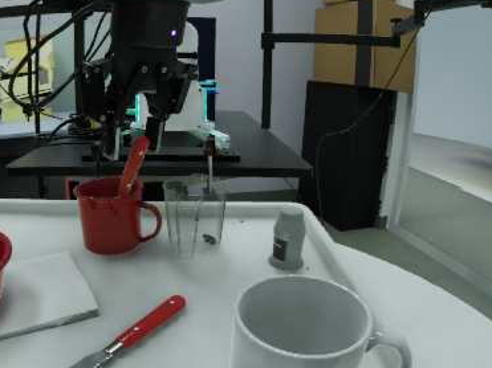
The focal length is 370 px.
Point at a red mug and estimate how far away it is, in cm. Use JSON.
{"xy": [96, 201], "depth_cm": 41.6}
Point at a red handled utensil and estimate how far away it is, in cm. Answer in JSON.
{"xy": [135, 159], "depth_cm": 38.9}
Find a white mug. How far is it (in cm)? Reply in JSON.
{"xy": [275, 338], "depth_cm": 25.0}
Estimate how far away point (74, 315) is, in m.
0.32
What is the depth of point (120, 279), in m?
0.40
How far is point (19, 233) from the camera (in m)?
0.49
